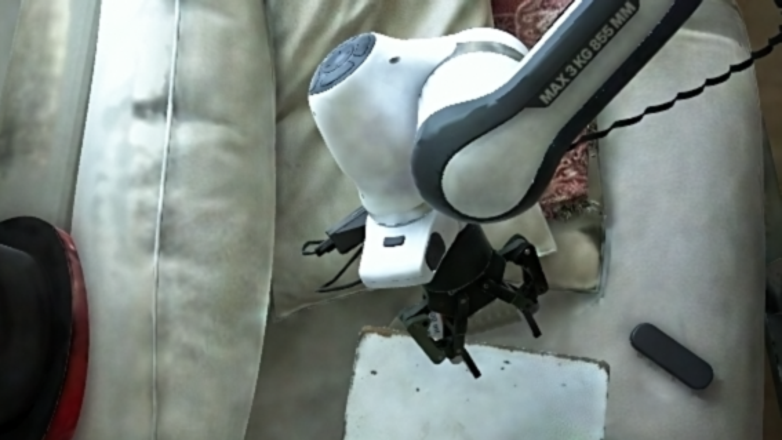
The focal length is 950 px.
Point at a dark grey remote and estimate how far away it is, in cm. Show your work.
Location: (664, 348)
Edges: (633, 329), (710, 383)
Span in pixels = √((710 − 633)² + (383 − 329)²) = 94 px
Real span ≈ 11.4 cm
Depth = focal length × real span ÷ span in pixels = 950 × 11.4 ÷ 94 = 115.2 cm
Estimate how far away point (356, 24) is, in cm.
112.8
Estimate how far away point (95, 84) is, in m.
1.02
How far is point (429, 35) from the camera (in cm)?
115.6
